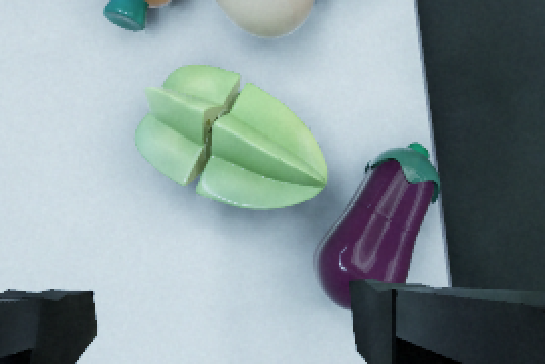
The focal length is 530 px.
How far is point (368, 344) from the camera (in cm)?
12.1
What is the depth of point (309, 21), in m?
0.253
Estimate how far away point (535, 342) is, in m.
0.063
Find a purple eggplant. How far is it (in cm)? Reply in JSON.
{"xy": [368, 249], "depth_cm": 20.5}
